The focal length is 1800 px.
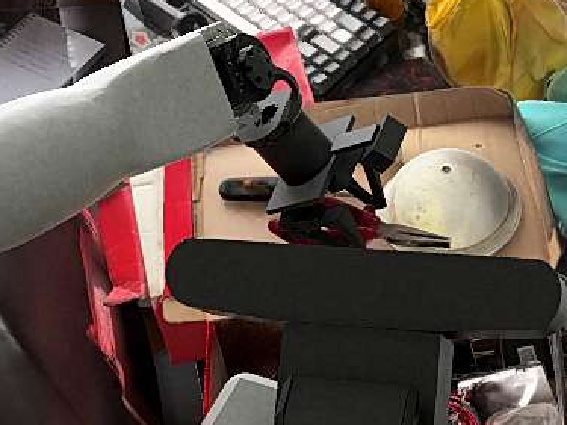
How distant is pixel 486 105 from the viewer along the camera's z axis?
1.87 meters

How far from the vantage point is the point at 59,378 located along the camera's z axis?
170.4 centimetres

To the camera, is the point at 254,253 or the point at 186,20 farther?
the point at 186,20

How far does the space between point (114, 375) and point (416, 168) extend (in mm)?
401

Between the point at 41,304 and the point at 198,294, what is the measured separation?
98.3cm

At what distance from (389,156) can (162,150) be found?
0.22m

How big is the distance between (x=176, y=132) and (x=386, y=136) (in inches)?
8.08

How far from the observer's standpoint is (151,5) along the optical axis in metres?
2.20

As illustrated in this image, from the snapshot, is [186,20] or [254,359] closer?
[254,359]

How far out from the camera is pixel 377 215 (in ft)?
5.82

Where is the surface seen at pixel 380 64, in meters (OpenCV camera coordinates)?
(0.114, -0.174, 2.115)

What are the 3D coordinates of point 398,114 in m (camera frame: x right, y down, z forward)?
(0.120, -0.103, 1.883)

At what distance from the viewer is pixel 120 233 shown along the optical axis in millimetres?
1850

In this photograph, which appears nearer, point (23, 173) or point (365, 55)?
point (23, 173)

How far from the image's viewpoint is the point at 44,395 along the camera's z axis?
165.2cm

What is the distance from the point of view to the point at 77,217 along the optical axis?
77.49 inches

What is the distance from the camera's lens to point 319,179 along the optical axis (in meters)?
1.62
